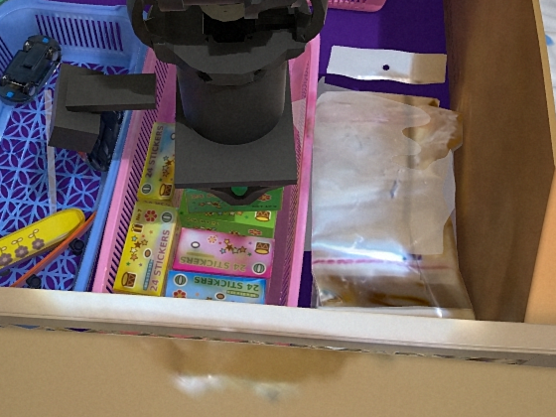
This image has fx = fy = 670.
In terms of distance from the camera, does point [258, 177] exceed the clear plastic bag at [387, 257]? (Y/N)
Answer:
N
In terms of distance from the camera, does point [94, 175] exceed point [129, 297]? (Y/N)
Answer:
Y
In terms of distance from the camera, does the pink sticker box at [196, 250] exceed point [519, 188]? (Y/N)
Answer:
Y
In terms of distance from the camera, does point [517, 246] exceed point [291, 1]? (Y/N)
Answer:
Y
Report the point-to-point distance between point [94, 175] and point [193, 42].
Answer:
approximately 9.2 inches
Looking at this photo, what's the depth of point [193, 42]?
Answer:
approximately 12.2 inches
